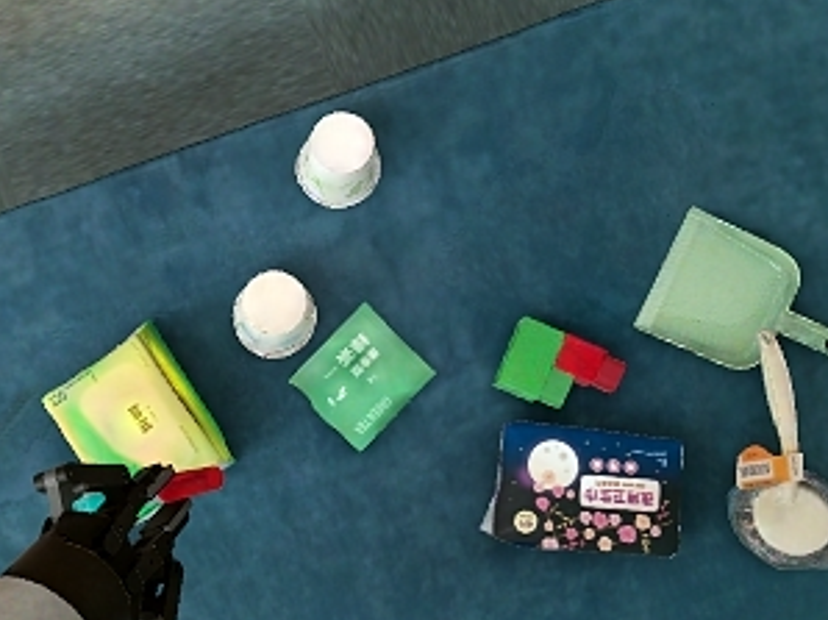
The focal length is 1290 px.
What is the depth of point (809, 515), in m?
1.075
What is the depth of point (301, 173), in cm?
114.0
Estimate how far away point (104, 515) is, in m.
0.749
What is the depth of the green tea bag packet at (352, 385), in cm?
113.9
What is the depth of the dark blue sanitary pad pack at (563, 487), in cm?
106.1
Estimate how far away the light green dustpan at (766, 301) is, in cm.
113.6
